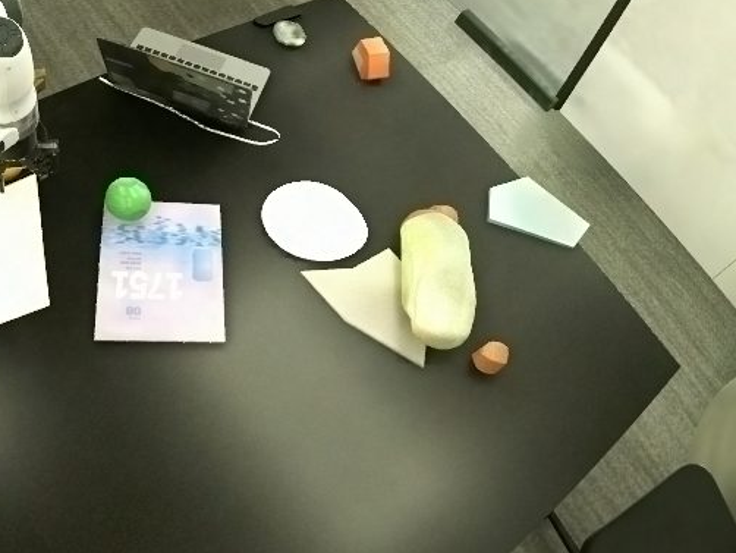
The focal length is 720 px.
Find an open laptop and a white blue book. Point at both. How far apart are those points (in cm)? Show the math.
Open laptop: pixel (172, 74), depth ≈ 128.2 cm
White blue book: pixel (172, 277), depth ≈ 121.6 cm
Difference across the image ≈ 36.8 cm
Depth difference = 128.2 − 121.6 = 6.6 cm
Straight-line distance = √(difference across the image² + depth difference²) = √(36.8² + 6.6²) = 37.4 cm
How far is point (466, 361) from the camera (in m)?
1.252
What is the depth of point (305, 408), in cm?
115.2
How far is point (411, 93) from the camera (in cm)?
158.6
